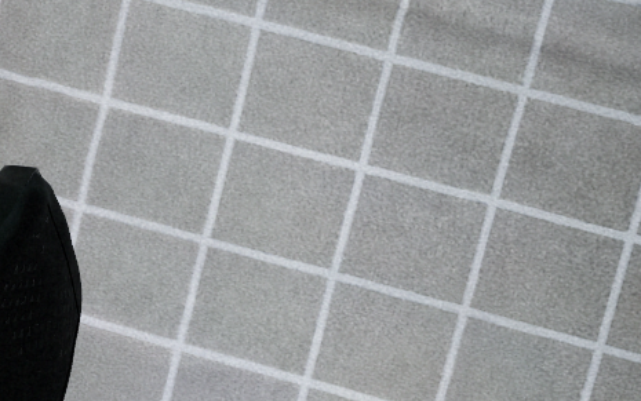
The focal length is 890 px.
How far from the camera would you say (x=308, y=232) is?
31.5 centimetres

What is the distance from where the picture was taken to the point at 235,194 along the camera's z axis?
1.039 feet

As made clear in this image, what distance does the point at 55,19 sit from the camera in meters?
0.320

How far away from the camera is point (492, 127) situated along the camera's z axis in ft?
1.002

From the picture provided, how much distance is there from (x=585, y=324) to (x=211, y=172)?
14.1cm

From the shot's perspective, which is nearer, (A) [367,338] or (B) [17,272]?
(B) [17,272]

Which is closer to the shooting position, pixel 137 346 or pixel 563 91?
pixel 563 91

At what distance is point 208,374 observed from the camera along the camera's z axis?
320 mm

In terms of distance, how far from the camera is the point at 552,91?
30.2 centimetres

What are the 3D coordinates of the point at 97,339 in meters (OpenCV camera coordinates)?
(-0.081, 0.051, 0.324)

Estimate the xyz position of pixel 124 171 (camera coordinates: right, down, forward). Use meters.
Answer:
(-0.070, -0.010, 0.321)

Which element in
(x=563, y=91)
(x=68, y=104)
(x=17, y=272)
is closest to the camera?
(x=17, y=272)

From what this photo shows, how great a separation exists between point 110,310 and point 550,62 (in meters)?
0.178

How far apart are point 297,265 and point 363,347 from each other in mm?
37

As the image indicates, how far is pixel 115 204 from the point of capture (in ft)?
1.055

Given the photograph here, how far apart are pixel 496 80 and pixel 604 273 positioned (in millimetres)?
76

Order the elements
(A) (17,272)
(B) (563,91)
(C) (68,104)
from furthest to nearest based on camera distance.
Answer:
(C) (68,104), (B) (563,91), (A) (17,272)

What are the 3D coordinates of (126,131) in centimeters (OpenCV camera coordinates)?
(-7.0, -2.5, 32.0)

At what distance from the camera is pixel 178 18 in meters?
0.314

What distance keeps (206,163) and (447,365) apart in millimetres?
111

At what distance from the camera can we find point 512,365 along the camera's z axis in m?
0.309

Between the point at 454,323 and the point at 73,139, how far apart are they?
0.151 metres

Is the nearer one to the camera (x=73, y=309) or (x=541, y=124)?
(x=73, y=309)
